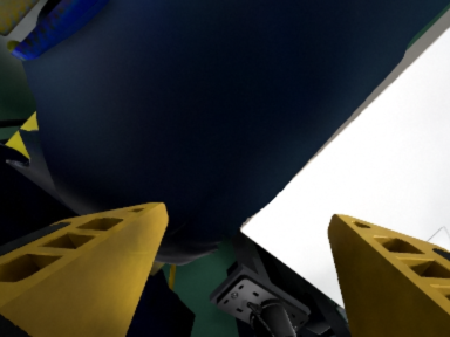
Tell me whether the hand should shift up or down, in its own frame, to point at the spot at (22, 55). Up.
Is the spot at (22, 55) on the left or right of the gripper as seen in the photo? Left.
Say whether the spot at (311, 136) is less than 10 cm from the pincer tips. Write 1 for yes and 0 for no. 0
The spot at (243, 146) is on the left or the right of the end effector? Left.
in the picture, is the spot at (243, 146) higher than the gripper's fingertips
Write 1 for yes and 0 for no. 1.
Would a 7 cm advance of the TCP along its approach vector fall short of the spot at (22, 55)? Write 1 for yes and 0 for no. 1
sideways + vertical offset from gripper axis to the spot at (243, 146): 1.4 cm left, then 3.8 cm down.
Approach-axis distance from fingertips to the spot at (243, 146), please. Approx. 16.7 cm.
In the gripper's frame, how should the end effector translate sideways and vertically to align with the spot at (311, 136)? 8.0 cm right, then 2.7 cm down.
